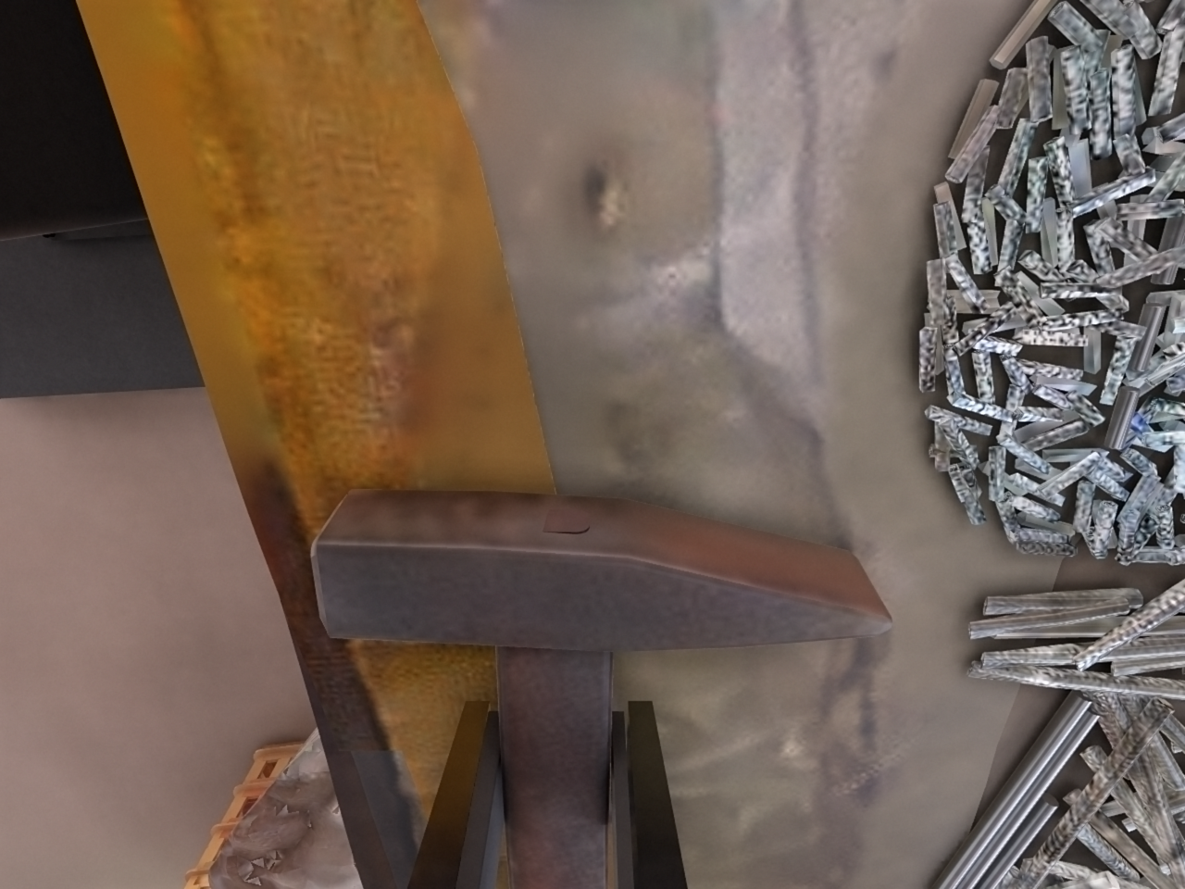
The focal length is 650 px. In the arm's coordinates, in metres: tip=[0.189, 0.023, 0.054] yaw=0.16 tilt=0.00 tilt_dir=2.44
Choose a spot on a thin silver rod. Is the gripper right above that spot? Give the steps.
Thin silver rod: pixel (1034, 757)
Where the gripper would land: (562, 690)
Offset right in the image ~ 0.092 m
Offset up in the image ~ -0.016 m
Image right, in the arm's axes = (cos(yaw), sin(yaw)) = (cos(0.16), sin(0.16)) = (0.987, 0.159)
Image up, in the arm's axes = (-sin(yaw), cos(yaw)) = (-0.159, 0.987)
Move = offset right * image right + offset up * image up = 0.092 * (0.987, 0.159) + (-0.016) * (-0.159, 0.987) = (0.093, -0.001) m
New position = tip + move = (0.189, 0.023) + (0.093, -0.001) = (0.282, 0.022) m
Distance to move = sqrt(0.093**2 + (-0.001)**2) = 0.093 m
Lined up (within 0.02 m)? 0.093 >= 0.02, so no
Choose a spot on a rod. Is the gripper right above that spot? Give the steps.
Rod: pixel (1116, 694)
Where the gripper would land: (562, 690)
Offset right in the image ~ 0.101 m
Offset up in the image ~ 0.001 m
Image right, in the arm's axes = (cos(yaw), sin(yaw)) = (cos(0.16), sin(0.16)) = (0.987, 0.159)
Image up, in the arm's axes = (-sin(yaw), cos(yaw)) = (-0.159, 0.987)
Move = offset right * image right + offset up * image up = 0.101 * (0.987, 0.159) + 0.001 * (-0.159, 0.987) = (0.100, 0.017) m
New position = tip + move = (0.189, 0.023) + (0.100, 0.017) = (0.289, 0.040) m
Distance to move = sqrt(0.100**2 + 0.017**2) = 0.101 m
Lined up (within 0.02 m)? 0.101 >= 0.02, so no
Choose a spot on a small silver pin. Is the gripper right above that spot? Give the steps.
Small silver pin: pixel (1118, 433)
Where the gripper would land: (562, 690)
Offset right in the image ~ 0.083 m
Offset up in the image ~ 0.055 m
Image right, in the arm's axes = (cos(yaw), sin(yaw)) = (cos(0.16), sin(0.16)) = (0.987, 0.159)
Image up, in the arm's axes = (-sin(yaw), cos(yaw)) = (-0.159, 0.987)
Move = offset right * image right + offset up * image up = 0.083 * (0.987, 0.159) + 0.055 * (-0.159, 0.987) = (0.073, 0.067) m
New position = tip + move = (0.189, 0.023) + (0.073, 0.067) = (0.262, 0.090) m
Distance to move = sqrt(0.073**2 + 0.067**2) = 0.099 m
Lined up (within 0.02 m)? 0.099 >= 0.02, so no
